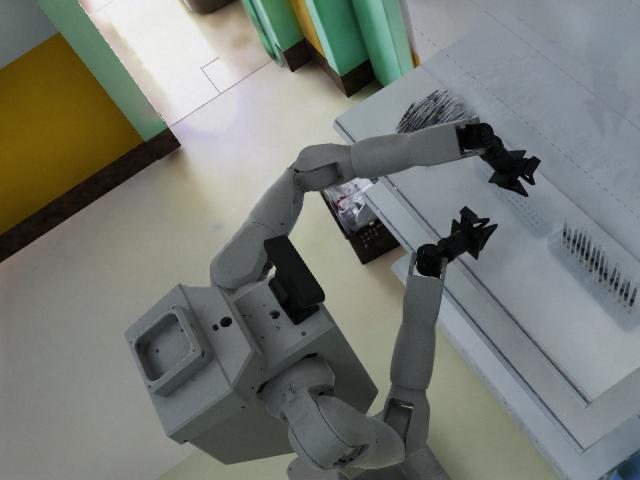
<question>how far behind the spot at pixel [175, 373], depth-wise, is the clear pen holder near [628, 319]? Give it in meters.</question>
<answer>0.40 m</answer>
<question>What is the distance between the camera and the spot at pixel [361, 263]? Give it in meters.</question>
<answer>3.36 m</answer>
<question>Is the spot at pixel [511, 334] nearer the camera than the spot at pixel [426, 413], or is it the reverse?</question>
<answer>The spot at pixel [426, 413]</answer>
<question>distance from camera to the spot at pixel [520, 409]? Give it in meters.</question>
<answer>2.68 m</answer>
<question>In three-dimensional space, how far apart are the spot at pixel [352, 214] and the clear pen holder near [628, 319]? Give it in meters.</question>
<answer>1.60 m</answer>
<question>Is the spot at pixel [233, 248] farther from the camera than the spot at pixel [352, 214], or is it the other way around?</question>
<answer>The spot at pixel [352, 214]</answer>
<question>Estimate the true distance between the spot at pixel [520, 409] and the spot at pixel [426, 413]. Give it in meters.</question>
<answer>1.11 m</answer>
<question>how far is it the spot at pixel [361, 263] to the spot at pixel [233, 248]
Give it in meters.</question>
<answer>1.78 m</answer>
